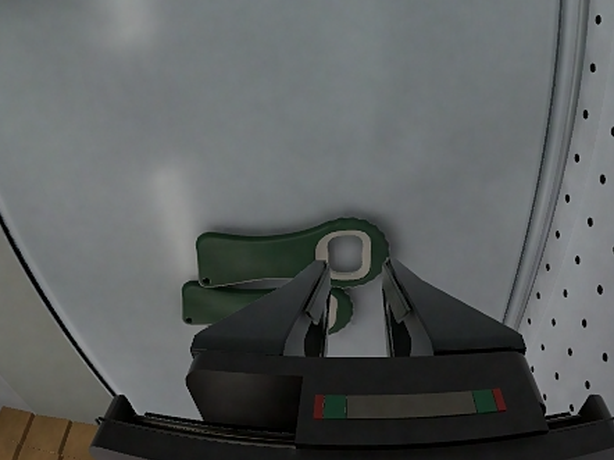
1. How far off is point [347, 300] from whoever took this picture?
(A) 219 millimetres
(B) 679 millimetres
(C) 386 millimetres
(A)
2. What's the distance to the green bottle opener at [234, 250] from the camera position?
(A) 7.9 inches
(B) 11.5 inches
(A)
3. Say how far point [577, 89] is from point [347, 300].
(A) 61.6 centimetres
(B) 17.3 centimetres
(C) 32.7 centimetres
(B)
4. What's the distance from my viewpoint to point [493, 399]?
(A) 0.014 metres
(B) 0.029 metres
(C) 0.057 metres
(C)
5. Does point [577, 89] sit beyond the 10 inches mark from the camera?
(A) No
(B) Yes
(A)
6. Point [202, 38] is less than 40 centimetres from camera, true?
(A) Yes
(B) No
(A)
